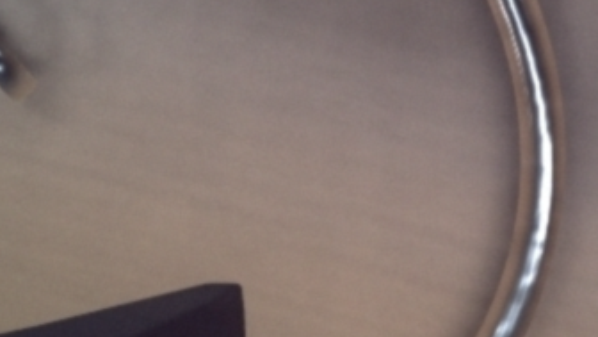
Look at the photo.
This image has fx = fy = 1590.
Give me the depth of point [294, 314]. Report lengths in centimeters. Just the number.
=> 15.6
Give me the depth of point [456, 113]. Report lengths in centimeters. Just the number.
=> 14.7
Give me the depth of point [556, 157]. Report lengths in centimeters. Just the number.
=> 14.3
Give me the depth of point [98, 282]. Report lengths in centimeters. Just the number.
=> 15.7
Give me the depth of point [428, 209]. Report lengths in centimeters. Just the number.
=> 15.1
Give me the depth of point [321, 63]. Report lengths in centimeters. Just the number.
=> 14.7
